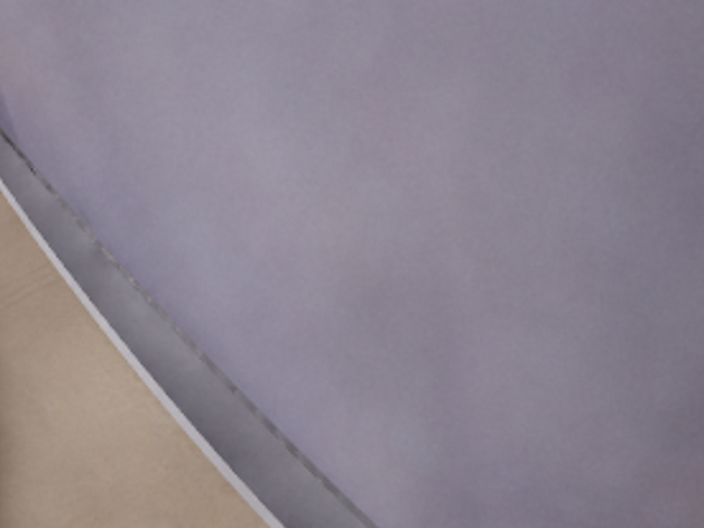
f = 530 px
[request] What's the z-distance of the spot at pixel 215,77 from the camera?
[reply] I'd estimate 0.124 meters.
[request] Compute the norm of the vector from the spot at pixel 205,429 to the spot at pixel 572,511.
[reply] Looks like 0.175 meters.
[request] Camera-to-spot at pixel 610,432 range?
[reply] Maybe 0.088 meters.
[request] Tell me if the spot at pixel 572,511 is beyond 0.2 meters from the camera. True or false?
[reply] False
[request] quick q: the spot at pixel 169,26 under 0.08 meters from the cam? True or false?
[reply] False
[request] Judging from the image, how far is the spot at pixel 113,457 from the spot at pixel 215,77?
[reply] ~0.133 meters
